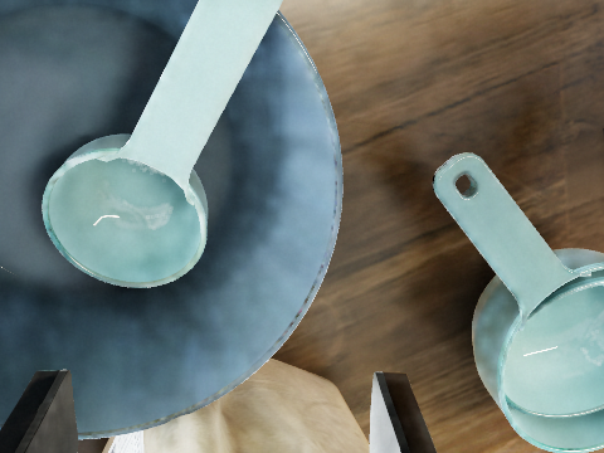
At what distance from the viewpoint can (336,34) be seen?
272 millimetres

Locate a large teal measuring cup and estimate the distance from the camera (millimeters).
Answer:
(530, 258), 263 millimeters

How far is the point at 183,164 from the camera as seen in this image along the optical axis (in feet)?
0.72

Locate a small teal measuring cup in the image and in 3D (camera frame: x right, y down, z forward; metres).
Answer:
[134, 242], at (-0.070, 0.007, 0.266)

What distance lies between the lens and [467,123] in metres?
0.30

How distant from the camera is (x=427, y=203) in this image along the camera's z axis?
1.005ft

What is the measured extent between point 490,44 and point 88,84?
0.570 feet

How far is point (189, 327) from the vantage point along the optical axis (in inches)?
10.07

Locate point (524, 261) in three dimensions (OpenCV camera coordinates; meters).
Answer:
(0.088, 0.014, 0.263)

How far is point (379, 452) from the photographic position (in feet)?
0.43

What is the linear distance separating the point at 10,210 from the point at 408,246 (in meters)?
0.18

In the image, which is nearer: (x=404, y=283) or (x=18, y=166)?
(x=18, y=166)

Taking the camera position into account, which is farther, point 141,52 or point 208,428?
point 141,52

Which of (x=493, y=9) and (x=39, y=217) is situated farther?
(x=493, y=9)

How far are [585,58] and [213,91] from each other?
0.621 feet

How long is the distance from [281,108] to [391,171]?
83 millimetres

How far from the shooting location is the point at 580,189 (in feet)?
1.06

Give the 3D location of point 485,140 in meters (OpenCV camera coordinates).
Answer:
(0.084, -0.040, 0.304)

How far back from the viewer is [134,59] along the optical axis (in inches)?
9.97
